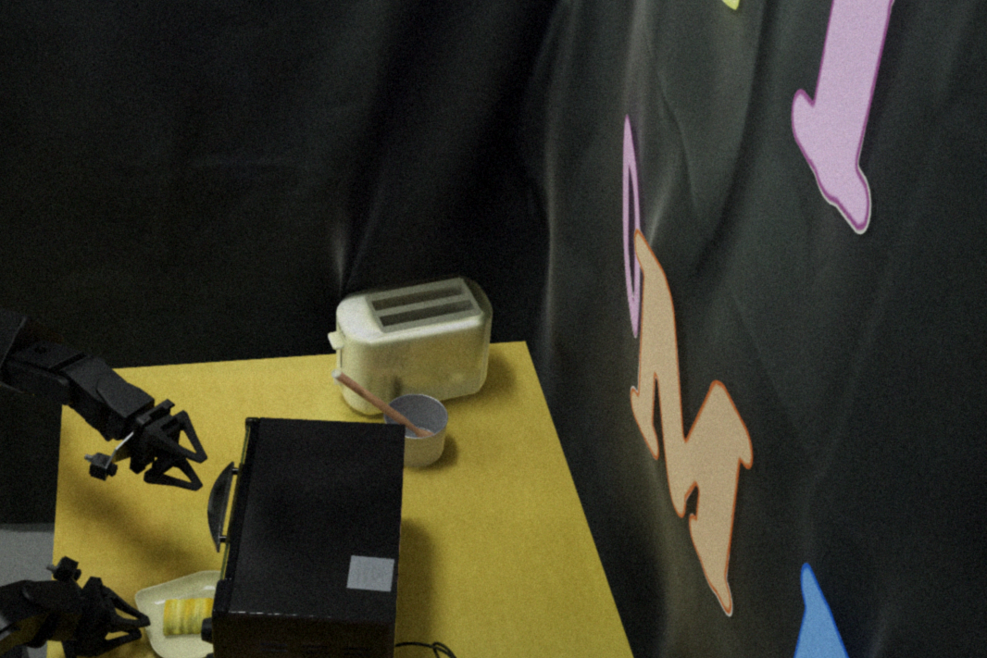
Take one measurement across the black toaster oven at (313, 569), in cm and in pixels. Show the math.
True size ≈ 22.5 cm
Endpoints: (222, 565), (398, 573)
Size in the image = √((398 - 222)² + (573 - 565)²) = 176 px
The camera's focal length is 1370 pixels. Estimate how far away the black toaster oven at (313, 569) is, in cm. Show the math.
Distance from the camera = focal length · true size / size in the image = 1370 · 22.5 / 176 = 175.1 cm
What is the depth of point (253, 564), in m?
1.749
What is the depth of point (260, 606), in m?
1.699
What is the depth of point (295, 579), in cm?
173.2
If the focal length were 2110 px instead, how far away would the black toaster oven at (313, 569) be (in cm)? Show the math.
Distance from the camera = focal length · true size / size in the image = 2110 · 22.5 / 176 = 269.7 cm
